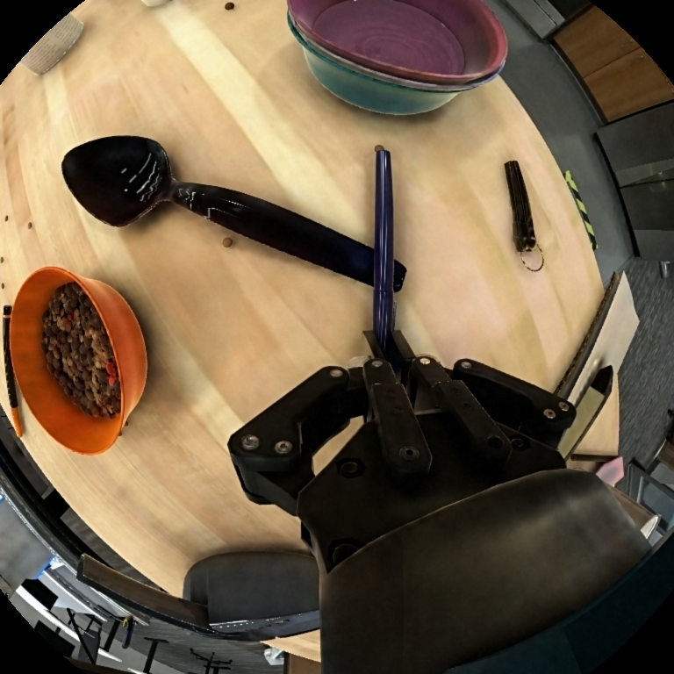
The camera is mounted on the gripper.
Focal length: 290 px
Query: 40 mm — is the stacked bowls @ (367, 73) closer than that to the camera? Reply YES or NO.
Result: NO.
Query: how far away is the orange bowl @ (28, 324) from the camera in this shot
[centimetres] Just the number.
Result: 12.0
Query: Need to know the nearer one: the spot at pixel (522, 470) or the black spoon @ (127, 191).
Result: spot at pixel (522, 470)
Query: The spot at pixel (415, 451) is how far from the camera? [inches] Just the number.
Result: 2.7
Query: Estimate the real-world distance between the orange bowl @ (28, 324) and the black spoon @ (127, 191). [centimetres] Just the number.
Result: 11.9
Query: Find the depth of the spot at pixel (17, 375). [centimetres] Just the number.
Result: 11.3
